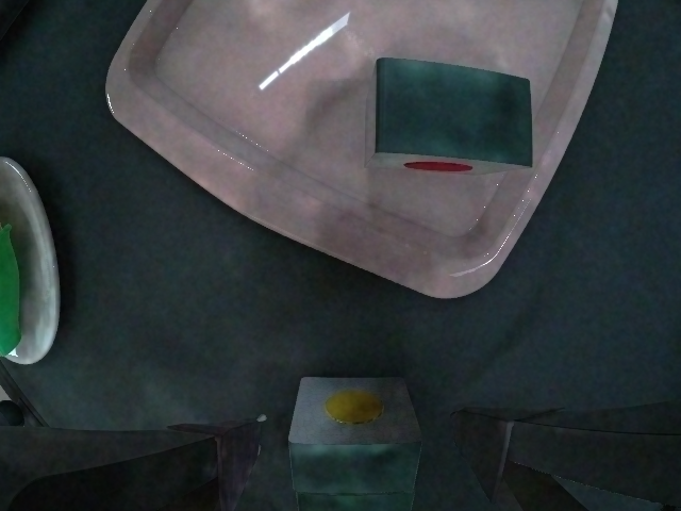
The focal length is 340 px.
How far forward, along the gripper's axis, is the point at 388,312 from the tips of the jaws? Roughly is fine.
It's 3 cm.
What about the point at 311,3, within 7 cm of the jaw tips?
No.
Figure out whether the point at 388,312 lies left or right of the hand.
Confirmed: right.
How far left or right should I steer the arm to line up with the point at 590,129? Roughly is fine.
Roughly 9 cm to the right.
How much distance separates the camera from the point at 590,129? Roughly is fine.
Around 10 cm.
